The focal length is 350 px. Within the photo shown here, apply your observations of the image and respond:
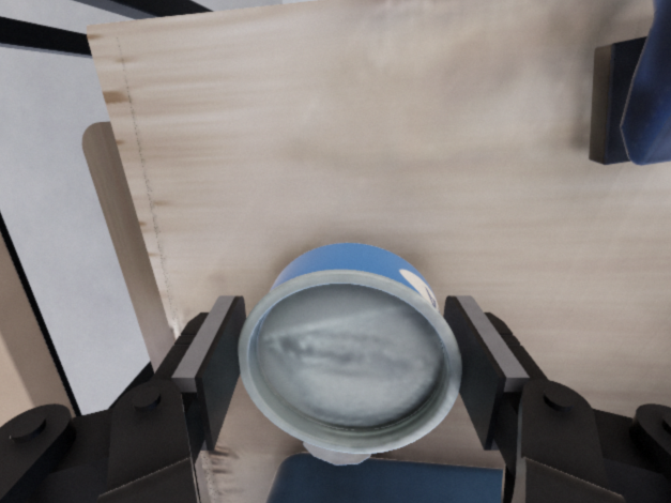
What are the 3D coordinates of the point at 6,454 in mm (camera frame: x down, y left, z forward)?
(34, 55, 60)

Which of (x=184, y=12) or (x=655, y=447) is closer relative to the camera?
(x=655, y=447)

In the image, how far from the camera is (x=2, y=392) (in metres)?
0.22

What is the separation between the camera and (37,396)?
8.78 inches

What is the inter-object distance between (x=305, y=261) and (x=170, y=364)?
4.6cm

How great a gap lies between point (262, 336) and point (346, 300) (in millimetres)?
30

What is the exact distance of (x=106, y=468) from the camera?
66 mm

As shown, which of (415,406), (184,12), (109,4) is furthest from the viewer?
(184,12)

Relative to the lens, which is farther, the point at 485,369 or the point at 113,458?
the point at 485,369

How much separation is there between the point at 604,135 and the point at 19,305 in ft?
0.96

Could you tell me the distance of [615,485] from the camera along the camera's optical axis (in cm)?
6.7

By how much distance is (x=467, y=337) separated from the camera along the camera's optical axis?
9.6 cm

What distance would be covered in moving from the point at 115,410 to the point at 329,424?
0.239 ft

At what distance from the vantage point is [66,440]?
0.07 metres

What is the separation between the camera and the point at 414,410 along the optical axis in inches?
4.56

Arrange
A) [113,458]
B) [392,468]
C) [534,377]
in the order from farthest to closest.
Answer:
[392,468]
[534,377]
[113,458]

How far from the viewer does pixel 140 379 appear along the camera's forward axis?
0.83 metres

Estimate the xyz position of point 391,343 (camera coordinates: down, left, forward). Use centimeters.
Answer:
(2.7, -1.7, 10.7)

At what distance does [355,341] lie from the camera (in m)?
0.11

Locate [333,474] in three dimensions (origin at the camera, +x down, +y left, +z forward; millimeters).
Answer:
(100, 1, 165)

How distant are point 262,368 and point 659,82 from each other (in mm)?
129
